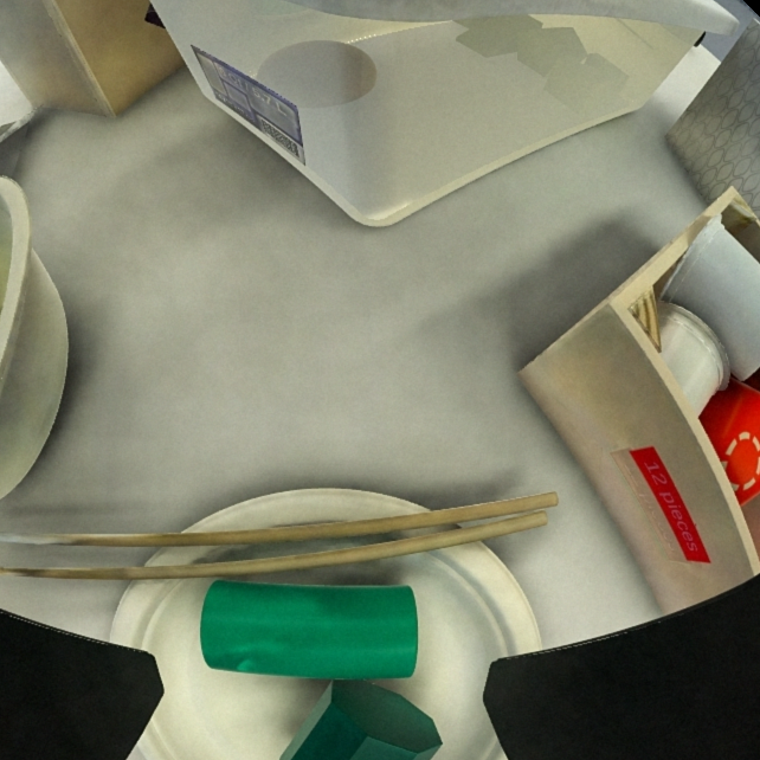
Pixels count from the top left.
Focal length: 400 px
Input: How far to the side of the end effector does pixel 707,244 lie? In inches, please.
Output: right 4.8 inches
Input: To get the tool pointing straight at the white cylinder at 746,310, which way do I go and by how much? In inches, please.
Output: right 5.1 inches, up 3.4 inches
Input: How far must the end effector travel sideways and vertically to aim directly at the chopstick at 504,510? In inches, please.
Output: right 2.1 inches, up 0.9 inches
Input: How far am I from the wooden chopstick at 113,573, measured at the fingertips? In inches, please.
Output: 3.1 inches
Input: What's the spacing between the jaw tips and pixel 478,206? In inches, please.
Output: 7.3 inches
Input: After going 0.85 inches forward, am I still short of the chopstick at 504,510? (yes/no)
Output: yes
Input: Tell the distance of the fingers tips to pixel 285,227. In inches, please.
Output: 6.3 inches
